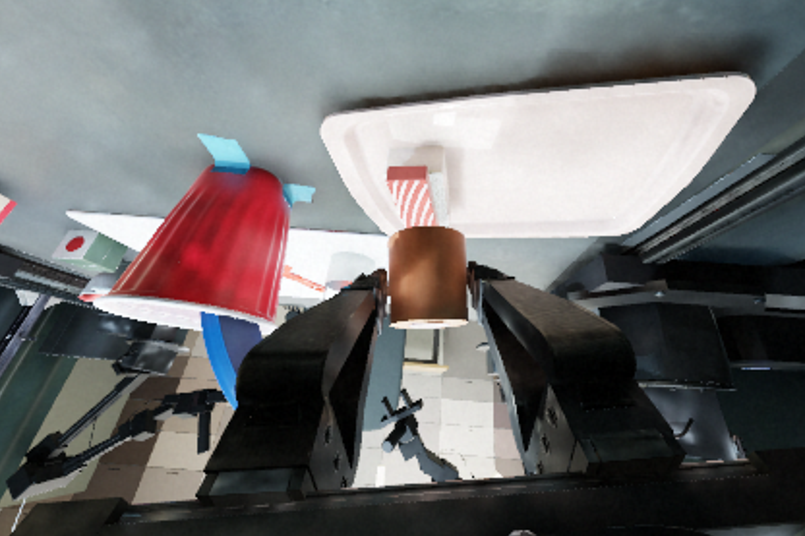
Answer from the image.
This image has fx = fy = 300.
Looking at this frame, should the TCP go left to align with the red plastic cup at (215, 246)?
yep
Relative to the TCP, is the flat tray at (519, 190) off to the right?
yep
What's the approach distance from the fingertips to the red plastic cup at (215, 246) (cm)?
4.4 cm
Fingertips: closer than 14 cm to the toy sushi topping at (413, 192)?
yep
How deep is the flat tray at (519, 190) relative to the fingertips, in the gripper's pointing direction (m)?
0.089 m
